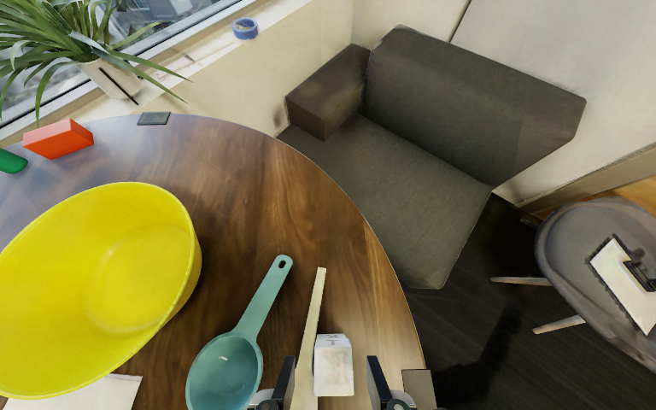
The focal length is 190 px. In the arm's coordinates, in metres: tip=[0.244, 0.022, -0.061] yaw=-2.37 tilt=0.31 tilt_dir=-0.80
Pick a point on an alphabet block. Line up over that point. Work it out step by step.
Alphabet block: at (336, 359)
Where the gripper would land: (331, 363)
Error right in the image: about 0.004 m
Error up in the image: about 0.003 m
Image right, in the arm's axes = (cos(yaw), sin(yaw)) = (cos(-2.37), sin(-2.37)) = (-0.717, -0.697)
Image up, in the arm's axes = (-sin(yaw), cos(yaw)) = (0.697, -0.717)
Move = error right * image right + error up * image up = 0.004 * (-0.717, -0.697) + 0.003 * (0.697, -0.717) = (-0.001, -0.005) m
Goal = tip + move = (0.244, 0.022) + (-0.001, -0.005) = (0.243, 0.017) m
Length of the move = sqrt((-0.001)^2 + (-0.005)^2) = 0.005 m
Lined up before the move (within 0.02 m)? 0.005 < 0.02, so yes
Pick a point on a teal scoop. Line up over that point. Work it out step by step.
Teal scoop: at (224, 357)
Where the gripper would land: (331, 363)
Error right in the image: about -0.107 m
Error up in the image: about -0.009 m, ignoring height (the point only appears above the landing spot because of the viewpoint)
Image right, in the arm's axes = (cos(yaw), sin(yaw)) = (cos(-2.37), sin(-2.37)) = (-0.717, -0.697)
Image up, in the arm's axes = (-sin(yaw), cos(yaw)) = (0.697, -0.717)
Move = error right * image right + error up * image up = -0.107 * (-0.717, -0.697) + (-0.009) * (0.697, -0.717) = (0.070, 0.081) m
Goal = tip + move = (0.244, 0.022) + (0.070, 0.081) = (0.314, 0.103) m
Length of the move = sqrt(0.070^2 + 0.081^2) = 0.107 m
Lined up before the move (within 0.02 m)? 0.107 >= 0.02, so no
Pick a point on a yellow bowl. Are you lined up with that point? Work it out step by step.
Yellow bowl: at (53, 279)
Where the gripper would land: (331, 363)
Error right in the image: about -0.281 m
Error up in the image: about 0.063 m
Image right, in the arm's axes = (cos(yaw), sin(yaw)) = (cos(-2.37), sin(-2.37)) = (-0.717, -0.697)
Image up, in the arm's axes = (-sin(yaw), cos(yaw)) = (0.697, -0.717)
Move = error right * image right + error up * image up = -0.281 * (-0.717, -0.697) + 0.063 * (0.697, -0.717) = (0.245, 0.151) m
Goal = tip + move = (0.244, 0.022) + (0.245, 0.151) = (0.489, 0.173) m
Length of the move = sqrt(0.245^2 + 0.151^2) = 0.288 m
Lined up (within 0.02 m)? 0.288 >= 0.02, so no
